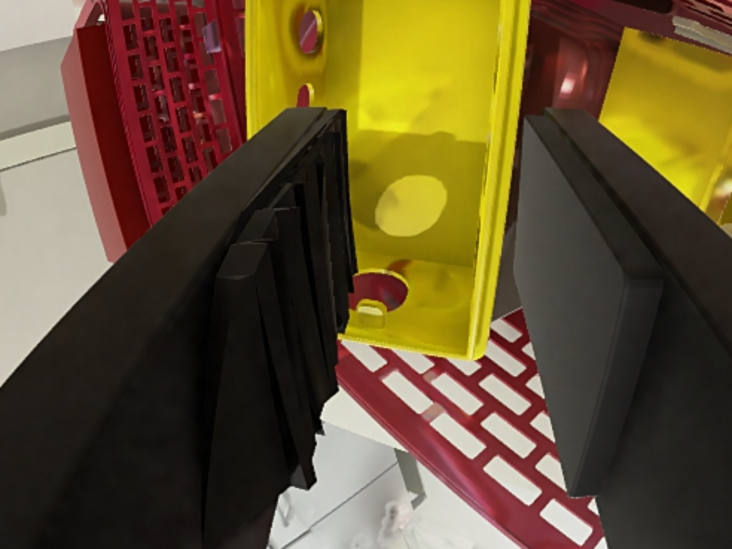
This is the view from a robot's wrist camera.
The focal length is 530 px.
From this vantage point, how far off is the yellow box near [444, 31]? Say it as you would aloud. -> Thirteen centimetres
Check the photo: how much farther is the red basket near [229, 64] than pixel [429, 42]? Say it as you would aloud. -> Seven centimetres
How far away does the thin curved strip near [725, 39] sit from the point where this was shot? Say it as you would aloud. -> Eleven centimetres
